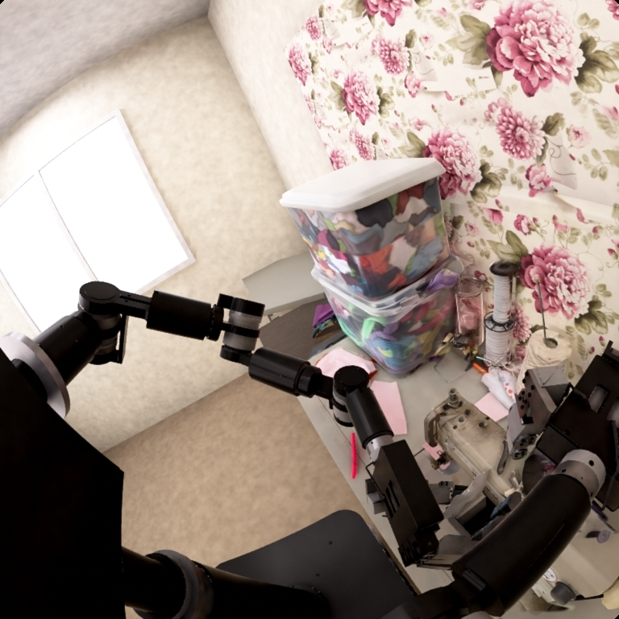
Prompt: What depth would a depth sensor at the camera report for point <57, 383>? Tell me briefly.
Response: The distance between the lens and point <57, 383> is 0.313 m.

Prompt: How far is point <247, 301> from the white spool at pixel <502, 279>? Answer in a sentence.
Response: The segment joining point <247, 301> and the white spool at pixel <502, 279> has a length of 0.573 m.

Prompt: I want to know how far the white spool at pixel <502, 279> is from the camera. Answer in a sentence.
Response: The camera's distance to the white spool at pixel <502, 279> comes out to 0.589 m.

Prompt: What's the depth of the clear jar at pixel <474, 289> in this frame? Answer in a sentence.
Response: The distance between the lens and the clear jar at pixel <474, 289> is 0.761 m.

